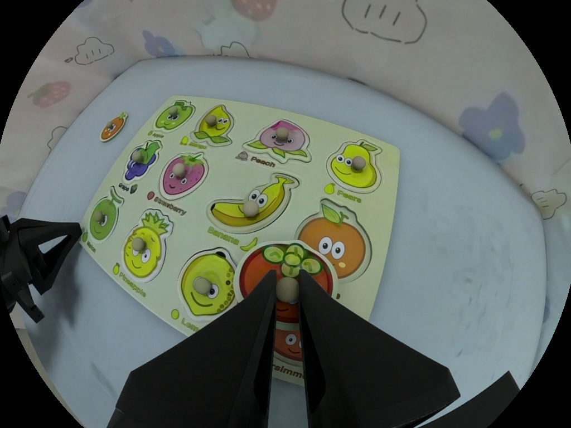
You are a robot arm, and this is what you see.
(1) In this picture, how far from the camera is the wooden fruit puzzle board at pixel [348, 225], in metres? A rough figure will do.
Solution: 0.15
(2) What side-to-side motion aligns the claw with the wooden fruit puzzle board at pixel [348, 225], in metres? A rough figure will do. Use signs: + is right.
Solution: 0.05
